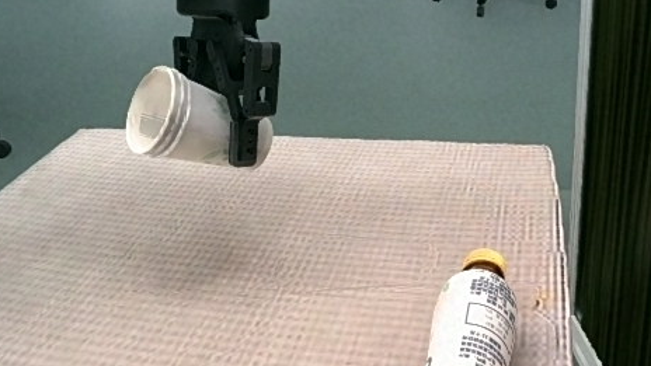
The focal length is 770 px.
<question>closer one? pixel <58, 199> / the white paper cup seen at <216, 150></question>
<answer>the white paper cup seen at <216, 150></answer>
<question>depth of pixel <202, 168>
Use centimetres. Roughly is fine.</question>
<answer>91 centimeters</answer>
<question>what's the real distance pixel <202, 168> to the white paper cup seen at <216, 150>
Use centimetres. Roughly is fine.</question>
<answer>27 centimeters</answer>
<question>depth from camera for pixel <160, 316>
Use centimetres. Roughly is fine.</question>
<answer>67 centimeters</answer>
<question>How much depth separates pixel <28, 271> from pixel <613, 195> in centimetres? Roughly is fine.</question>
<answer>47 centimeters</answer>
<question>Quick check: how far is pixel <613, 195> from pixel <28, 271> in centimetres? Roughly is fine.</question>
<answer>88 centimeters</answer>
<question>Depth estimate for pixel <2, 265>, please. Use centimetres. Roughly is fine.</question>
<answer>77 centimeters</answer>
